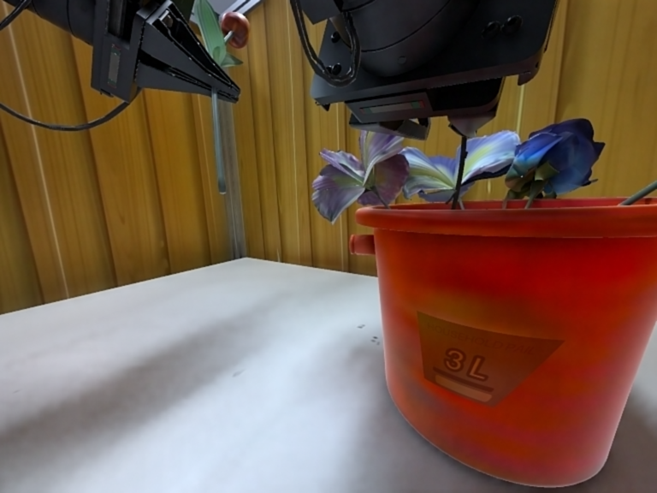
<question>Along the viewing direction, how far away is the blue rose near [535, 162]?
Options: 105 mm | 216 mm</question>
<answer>216 mm</answer>
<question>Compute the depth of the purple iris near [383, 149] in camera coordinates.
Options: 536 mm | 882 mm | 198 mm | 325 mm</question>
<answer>198 mm</answer>
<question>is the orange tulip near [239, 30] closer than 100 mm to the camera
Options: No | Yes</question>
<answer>No</answer>
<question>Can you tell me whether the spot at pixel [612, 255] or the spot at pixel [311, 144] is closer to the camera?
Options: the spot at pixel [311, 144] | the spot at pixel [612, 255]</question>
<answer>the spot at pixel [612, 255]</answer>
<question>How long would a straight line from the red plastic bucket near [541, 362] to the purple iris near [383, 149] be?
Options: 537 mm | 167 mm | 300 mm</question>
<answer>167 mm</answer>
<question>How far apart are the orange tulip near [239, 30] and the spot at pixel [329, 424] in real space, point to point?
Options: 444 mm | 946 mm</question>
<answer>444 mm</answer>
